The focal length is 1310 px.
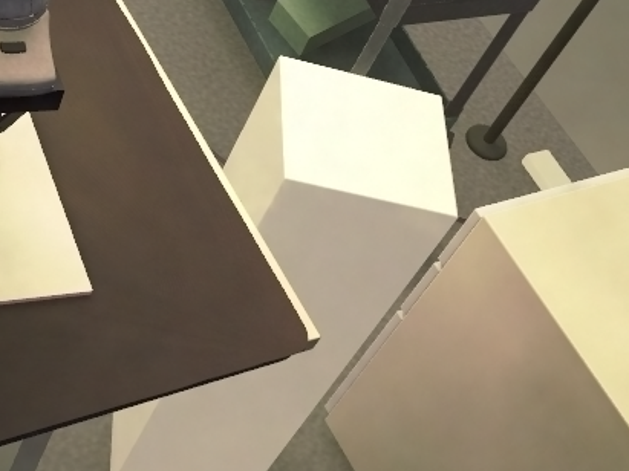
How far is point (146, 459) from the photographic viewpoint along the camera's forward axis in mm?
1989

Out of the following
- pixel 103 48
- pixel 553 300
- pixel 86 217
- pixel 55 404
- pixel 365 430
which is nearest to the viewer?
pixel 55 404

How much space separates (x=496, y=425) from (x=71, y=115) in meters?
0.854

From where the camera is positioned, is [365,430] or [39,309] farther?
[365,430]

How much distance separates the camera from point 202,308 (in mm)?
1273

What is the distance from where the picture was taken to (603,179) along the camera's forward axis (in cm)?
200.9

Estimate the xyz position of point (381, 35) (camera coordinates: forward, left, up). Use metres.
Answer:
(2.306, -0.115, 0.342)

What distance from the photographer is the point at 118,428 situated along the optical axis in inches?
81.92

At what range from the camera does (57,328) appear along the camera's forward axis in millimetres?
1195

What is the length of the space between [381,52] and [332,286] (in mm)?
1234

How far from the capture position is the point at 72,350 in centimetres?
118.6

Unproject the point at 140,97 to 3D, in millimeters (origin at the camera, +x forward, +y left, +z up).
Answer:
(1414, 187, 148)

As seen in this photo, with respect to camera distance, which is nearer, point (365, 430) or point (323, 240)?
point (323, 240)

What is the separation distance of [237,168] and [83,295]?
1.664 feet

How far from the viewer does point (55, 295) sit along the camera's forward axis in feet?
3.969

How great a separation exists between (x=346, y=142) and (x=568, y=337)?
0.432 metres

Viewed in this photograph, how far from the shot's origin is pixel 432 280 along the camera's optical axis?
1967mm

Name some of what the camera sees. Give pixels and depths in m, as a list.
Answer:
- cream cabinet (603, 380): 1.739 m
